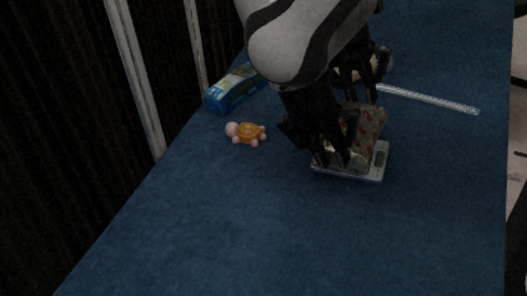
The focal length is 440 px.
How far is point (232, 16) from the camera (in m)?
1.414
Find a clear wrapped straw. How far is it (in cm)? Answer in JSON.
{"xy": [422, 98], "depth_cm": 89.7}
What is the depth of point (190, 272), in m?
0.683
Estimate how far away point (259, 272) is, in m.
0.666
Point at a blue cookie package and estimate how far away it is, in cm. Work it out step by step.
Position in the image: (224, 98)
Edge pixels: (223, 77), (242, 102)
Apparent size = sqrt((242 - 223)^2 + (102 - 77)^2) = 31 px
True size ≈ 6.8 cm
Depth = focal length * true size / apparent size = 440 * 6.8 / 31 = 96.5 cm
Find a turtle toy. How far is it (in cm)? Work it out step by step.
Position in the image: (247, 136)
Edge pixels: (224, 129), (265, 137)
Apparent size = sqrt((265 - 224)^2 + (137 - 129)^2) = 42 px
True size ≈ 8.4 cm
Depth = focal length * true size / apparent size = 440 * 8.4 / 42 = 88.0 cm
